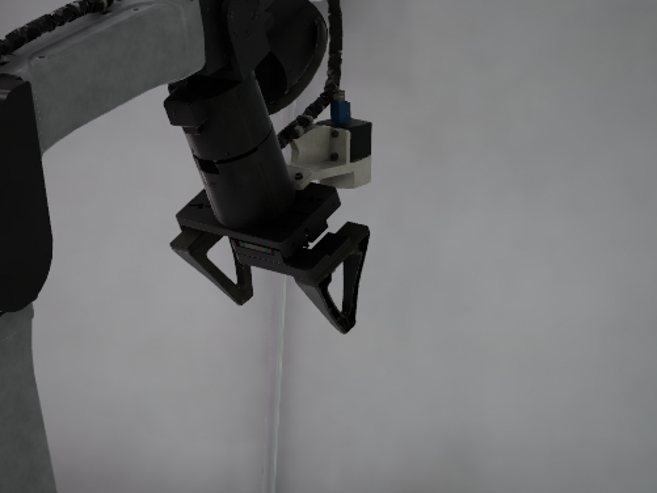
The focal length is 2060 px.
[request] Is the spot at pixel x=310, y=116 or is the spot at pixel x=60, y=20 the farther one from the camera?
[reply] The spot at pixel x=310, y=116.
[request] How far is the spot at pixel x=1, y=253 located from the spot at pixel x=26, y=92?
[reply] 8.8cm.
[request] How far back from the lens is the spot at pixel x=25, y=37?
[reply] 116.5cm.
